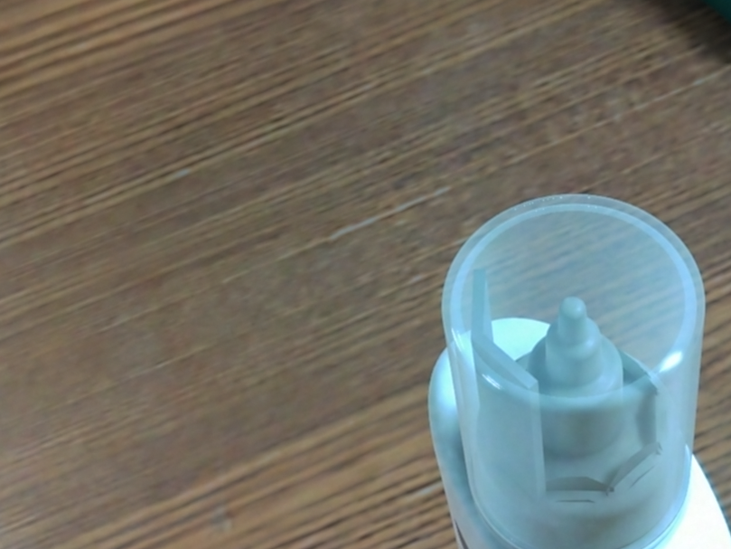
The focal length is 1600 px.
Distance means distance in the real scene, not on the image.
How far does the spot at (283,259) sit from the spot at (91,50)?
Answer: Approx. 0.087 m
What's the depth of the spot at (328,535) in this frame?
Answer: Approx. 0.325 m
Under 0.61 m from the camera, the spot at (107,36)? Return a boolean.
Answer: True
